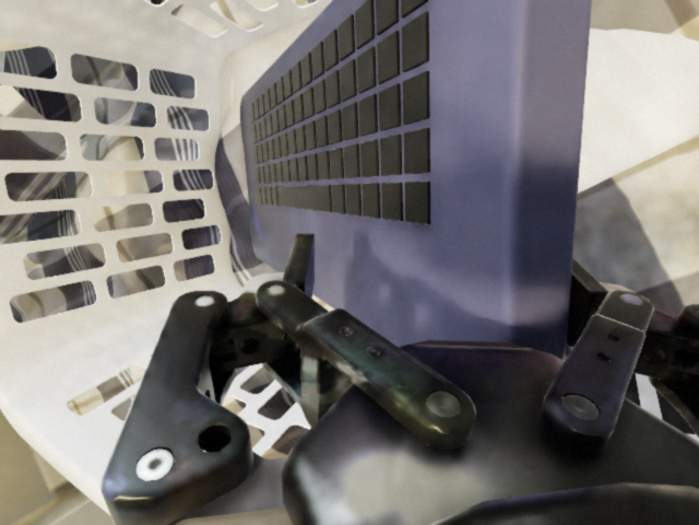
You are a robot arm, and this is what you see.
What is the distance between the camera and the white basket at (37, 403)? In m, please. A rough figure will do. Approx. 0.32 metres.
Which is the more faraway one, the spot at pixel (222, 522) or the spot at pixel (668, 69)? The spot at pixel (668, 69).
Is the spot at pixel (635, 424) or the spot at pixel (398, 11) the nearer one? The spot at pixel (635, 424).
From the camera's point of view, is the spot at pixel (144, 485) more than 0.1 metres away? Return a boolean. False
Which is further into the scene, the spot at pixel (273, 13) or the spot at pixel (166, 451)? The spot at pixel (273, 13).
